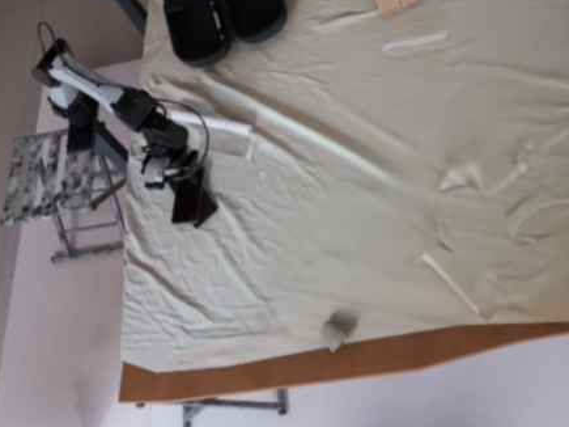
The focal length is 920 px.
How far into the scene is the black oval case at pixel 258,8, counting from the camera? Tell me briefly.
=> 2.55m from the camera.
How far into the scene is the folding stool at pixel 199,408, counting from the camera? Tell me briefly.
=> 2.55m from the camera.
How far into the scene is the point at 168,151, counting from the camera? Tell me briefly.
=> 2.20m from the camera.
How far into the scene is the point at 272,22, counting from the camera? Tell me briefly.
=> 2.50m from the camera.
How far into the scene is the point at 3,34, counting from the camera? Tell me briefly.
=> 3.67m from the camera.
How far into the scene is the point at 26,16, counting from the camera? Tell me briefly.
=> 3.67m from the camera.
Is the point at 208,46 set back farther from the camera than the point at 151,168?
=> yep
